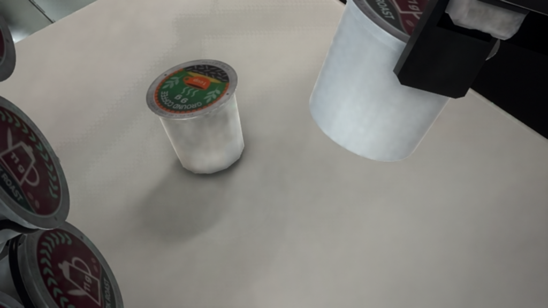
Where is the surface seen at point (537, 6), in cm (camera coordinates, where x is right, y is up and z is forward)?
(6.5, 3.6, 32.3)

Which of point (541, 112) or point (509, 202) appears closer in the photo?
point (509, 202)

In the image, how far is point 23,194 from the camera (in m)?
0.413

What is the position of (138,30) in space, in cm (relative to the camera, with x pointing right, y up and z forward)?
(-8.6, 7.9, 83.7)

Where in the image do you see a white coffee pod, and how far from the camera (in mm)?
[205, 107], 682 mm

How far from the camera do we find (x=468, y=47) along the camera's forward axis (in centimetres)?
36.0

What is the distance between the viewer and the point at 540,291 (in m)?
0.601

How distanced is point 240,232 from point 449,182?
110 mm

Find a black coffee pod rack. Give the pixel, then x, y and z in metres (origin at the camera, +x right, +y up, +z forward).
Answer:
(14, 263), at (-0.087, -0.037, 0.440)

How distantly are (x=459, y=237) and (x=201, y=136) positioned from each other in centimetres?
14.9

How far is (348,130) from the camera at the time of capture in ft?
1.288

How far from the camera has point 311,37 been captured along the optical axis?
79.1cm

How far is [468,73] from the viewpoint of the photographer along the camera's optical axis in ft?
1.199

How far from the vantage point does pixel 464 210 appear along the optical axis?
2.136ft

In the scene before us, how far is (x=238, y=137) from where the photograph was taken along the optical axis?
27.98 inches

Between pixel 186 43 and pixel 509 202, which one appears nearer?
pixel 509 202

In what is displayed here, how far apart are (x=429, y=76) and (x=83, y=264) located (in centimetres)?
16.1

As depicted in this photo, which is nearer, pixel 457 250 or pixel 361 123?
pixel 361 123

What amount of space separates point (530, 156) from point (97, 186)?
0.776 ft
